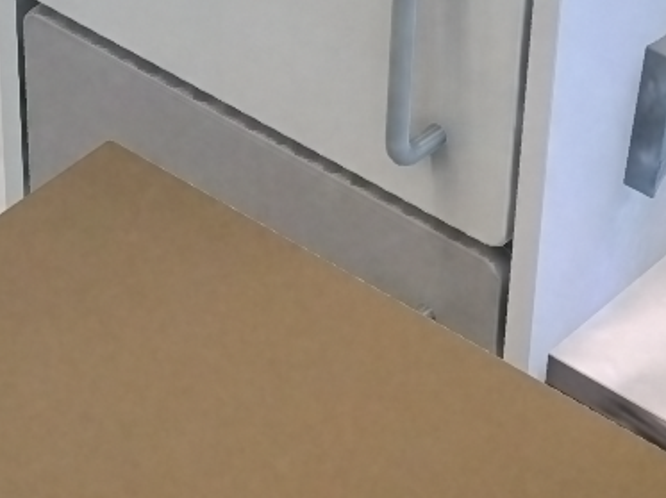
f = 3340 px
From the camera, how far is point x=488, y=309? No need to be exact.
Around 132 centimeters

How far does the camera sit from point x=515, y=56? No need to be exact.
Around 124 centimeters

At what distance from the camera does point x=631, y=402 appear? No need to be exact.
Around 131 centimeters

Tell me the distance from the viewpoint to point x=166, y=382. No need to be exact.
Around 117 centimeters

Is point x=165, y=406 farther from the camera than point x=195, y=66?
No

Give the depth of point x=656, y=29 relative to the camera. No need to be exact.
Around 128 centimeters

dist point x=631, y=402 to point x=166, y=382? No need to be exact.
Around 22 centimeters

